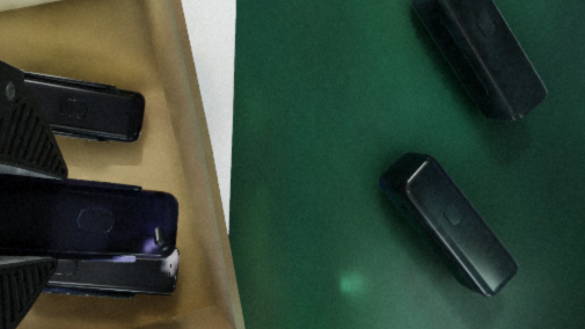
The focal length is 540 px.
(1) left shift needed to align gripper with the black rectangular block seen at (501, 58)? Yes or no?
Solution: No.
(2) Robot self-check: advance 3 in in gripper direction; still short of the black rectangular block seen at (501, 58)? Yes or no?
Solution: Yes.
